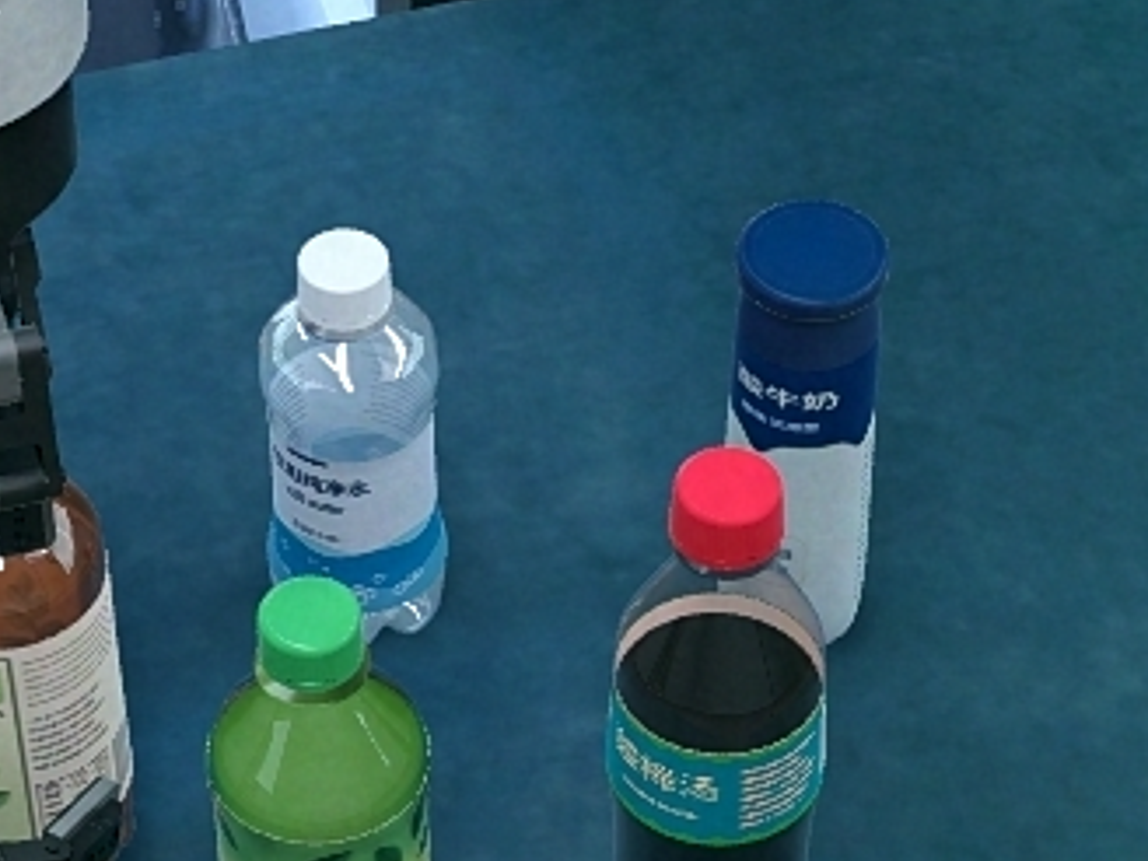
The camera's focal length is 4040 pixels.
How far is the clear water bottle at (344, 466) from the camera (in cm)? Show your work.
Real span: about 5.4 cm
Edges: (273, 469), (433, 463)
Apparent span = sqrt((433 - 273)^2 + (469 - 463)^2) = 160 px
Depth = focal length * real span / apparent span = 4040 * 5.4 / 160 = 136.3 cm
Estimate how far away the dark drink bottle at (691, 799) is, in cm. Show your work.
Real span: about 6.1 cm
Edges: (609, 792), (814, 811)
Apparent span = sqrt((814 - 609)^2 + (811 - 792)^2) = 206 px
Depth = focal length * real span / apparent span = 4040 * 6.1 / 206 = 119.6 cm
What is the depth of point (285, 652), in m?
1.147
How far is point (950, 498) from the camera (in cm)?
143.8
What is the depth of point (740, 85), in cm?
159.3
